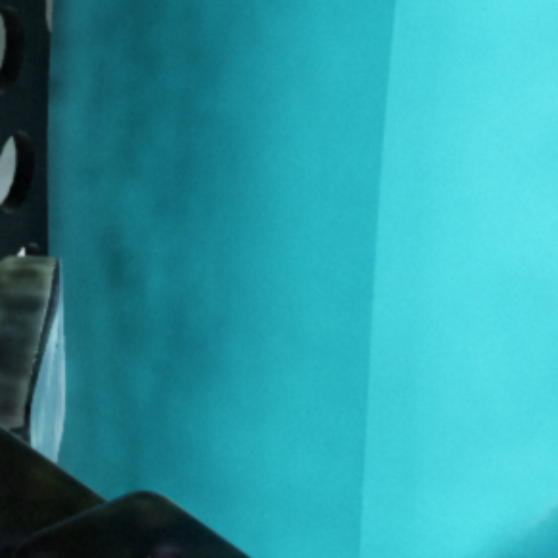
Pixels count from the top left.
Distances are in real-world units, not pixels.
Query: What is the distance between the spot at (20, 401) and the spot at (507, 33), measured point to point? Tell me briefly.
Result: Close to 5.8 centimetres.
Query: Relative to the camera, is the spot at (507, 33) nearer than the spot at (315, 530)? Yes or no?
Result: Yes.
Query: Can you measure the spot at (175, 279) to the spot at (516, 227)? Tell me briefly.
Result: approx 4.1 centimetres
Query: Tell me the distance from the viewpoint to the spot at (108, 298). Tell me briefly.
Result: Around 17.6 centimetres.
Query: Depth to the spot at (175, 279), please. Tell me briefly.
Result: Depth: 16.1 centimetres.
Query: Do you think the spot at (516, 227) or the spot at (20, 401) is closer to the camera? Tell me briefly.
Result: The spot at (20, 401) is closest.
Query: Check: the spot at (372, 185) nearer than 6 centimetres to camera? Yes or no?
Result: No.
